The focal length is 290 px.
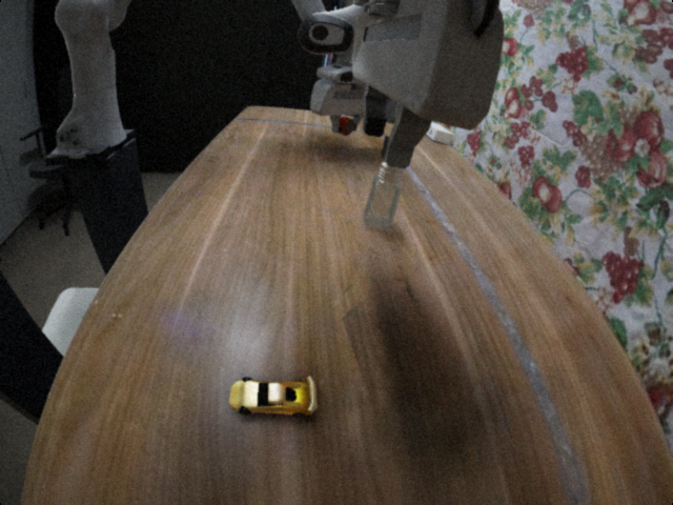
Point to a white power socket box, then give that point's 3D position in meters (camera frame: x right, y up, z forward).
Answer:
[444, 136], at (0.377, 0.406, 0.907)

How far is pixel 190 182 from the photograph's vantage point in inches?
17.21

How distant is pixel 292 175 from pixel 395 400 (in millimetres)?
414

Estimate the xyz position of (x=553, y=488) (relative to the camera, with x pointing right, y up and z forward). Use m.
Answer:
(0.197, -0.214, 0.144)

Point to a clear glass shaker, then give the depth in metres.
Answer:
(382, 195), 0.378 metres

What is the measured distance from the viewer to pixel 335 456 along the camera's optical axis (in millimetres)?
174

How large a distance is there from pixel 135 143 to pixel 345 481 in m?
0.82

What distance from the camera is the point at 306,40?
1.517ft

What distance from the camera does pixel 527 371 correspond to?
25.0 cm

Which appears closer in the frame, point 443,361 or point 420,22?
point 420,22

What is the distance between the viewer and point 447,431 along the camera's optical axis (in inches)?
7.74

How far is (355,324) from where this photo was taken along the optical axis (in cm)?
27.5

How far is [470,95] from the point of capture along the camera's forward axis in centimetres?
10.9

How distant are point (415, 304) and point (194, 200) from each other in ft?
1.13

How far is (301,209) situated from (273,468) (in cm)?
33.7

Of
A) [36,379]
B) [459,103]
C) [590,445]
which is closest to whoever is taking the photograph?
[459,103]

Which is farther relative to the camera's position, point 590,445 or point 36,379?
point 36,379

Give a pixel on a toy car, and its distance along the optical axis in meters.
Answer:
(260, 392), 0.193 meters

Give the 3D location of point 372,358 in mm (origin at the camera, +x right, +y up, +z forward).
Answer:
(33, -95, 247)

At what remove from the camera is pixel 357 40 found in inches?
9.08
